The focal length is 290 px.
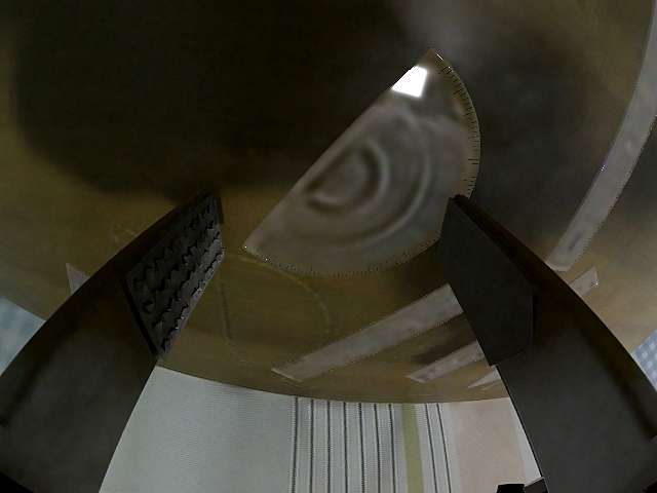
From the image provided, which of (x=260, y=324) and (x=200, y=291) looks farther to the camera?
(x=260, y=324)

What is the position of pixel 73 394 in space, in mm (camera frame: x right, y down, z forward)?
(-41, 24, 28)

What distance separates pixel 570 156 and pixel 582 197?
27 millimetres

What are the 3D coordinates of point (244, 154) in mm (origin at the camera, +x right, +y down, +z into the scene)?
(-29, -32, 94)

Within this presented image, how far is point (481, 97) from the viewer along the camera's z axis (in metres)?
0.08

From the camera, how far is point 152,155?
0.302 feet

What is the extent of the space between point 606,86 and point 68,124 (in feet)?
0.74

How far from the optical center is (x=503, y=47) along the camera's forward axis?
0.07 metres

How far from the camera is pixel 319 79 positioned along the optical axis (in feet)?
0.25

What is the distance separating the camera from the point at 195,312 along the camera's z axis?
15.5 cm

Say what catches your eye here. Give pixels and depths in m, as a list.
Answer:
- clear straight ruler (388, 326): 0.153 m
- clear half circle protractor (360, 186): 0.099 m

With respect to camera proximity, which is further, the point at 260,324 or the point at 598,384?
the point at 260,324

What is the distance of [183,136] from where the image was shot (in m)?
0.09

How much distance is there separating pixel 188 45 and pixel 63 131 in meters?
0.07

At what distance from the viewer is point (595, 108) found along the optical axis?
2.76 inches

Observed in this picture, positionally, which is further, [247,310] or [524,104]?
[247,310]

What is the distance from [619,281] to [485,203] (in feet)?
0.56

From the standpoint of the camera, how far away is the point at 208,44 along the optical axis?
2.68 inches
